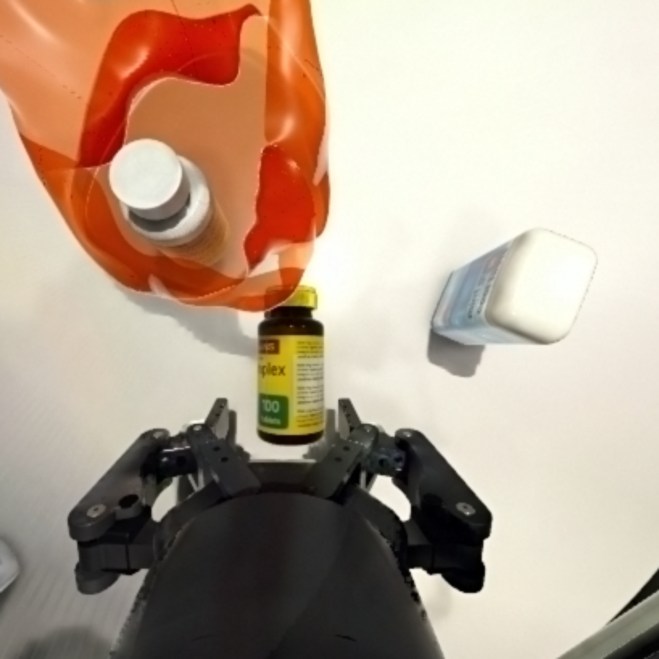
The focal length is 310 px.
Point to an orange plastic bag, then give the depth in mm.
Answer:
[229, 70], 210 mm

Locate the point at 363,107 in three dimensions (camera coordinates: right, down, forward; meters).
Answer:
(0.023, -0.196, 0.277)

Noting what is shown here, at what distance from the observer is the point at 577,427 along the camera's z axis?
28.6 centimetres

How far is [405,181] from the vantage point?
0.278 m

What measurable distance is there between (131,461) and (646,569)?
38.5cm

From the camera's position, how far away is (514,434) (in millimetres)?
278

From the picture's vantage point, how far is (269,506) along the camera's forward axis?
7.3 centimetres

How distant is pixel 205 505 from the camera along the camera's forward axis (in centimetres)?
10.5

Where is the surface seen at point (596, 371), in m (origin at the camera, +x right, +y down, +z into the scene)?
(0.209, 0.034, 0.292)

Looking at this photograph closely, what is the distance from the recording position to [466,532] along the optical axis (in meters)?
0.109

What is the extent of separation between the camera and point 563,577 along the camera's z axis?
27.7cm

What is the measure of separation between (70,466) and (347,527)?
0.268m

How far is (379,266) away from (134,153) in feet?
0.627

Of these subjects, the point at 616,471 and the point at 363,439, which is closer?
the point at 363,439

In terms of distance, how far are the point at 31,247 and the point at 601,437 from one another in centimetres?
49.6

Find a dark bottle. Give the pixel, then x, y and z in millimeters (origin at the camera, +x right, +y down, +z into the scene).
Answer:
[300,353], at (-24, 16, 207)

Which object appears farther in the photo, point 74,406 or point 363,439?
point 74,406

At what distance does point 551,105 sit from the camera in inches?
11.88

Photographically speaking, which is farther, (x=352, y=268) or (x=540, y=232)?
(x=352, y=268)
